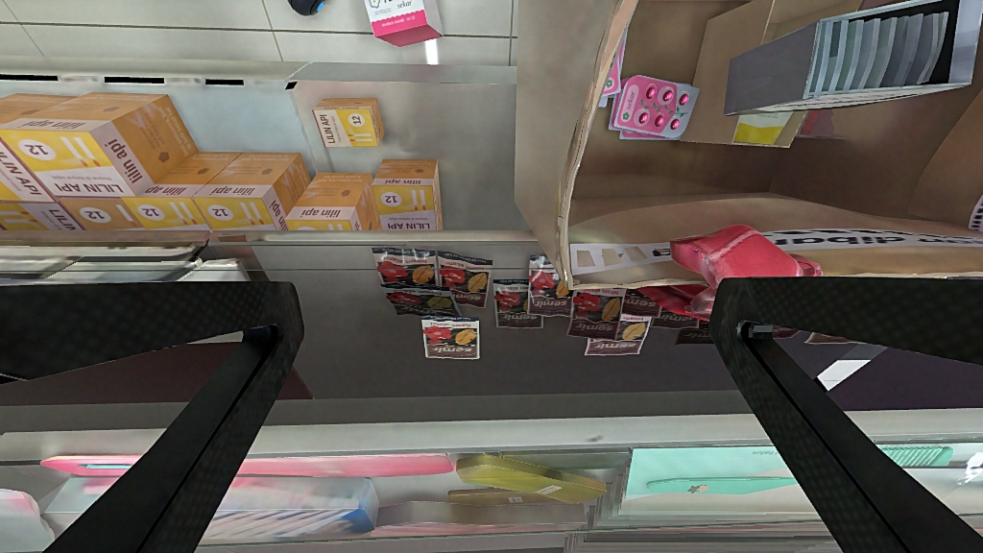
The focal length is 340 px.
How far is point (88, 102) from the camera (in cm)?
49.6
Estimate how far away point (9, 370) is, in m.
0.03
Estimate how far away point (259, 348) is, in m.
0.07
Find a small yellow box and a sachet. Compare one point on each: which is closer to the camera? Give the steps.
Small yellow box: pixel (356, 128), depth ≈ 52.7 cm
Sachet: pixel (410, 304), depth ≈ 44.1 cm
Compare the depths: 44.1 < 52.7
Closer: sachet
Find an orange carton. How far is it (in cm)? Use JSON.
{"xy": [86, 134], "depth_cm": 42.8}
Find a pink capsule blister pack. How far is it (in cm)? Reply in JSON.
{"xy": [666, 109], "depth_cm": 53.3}
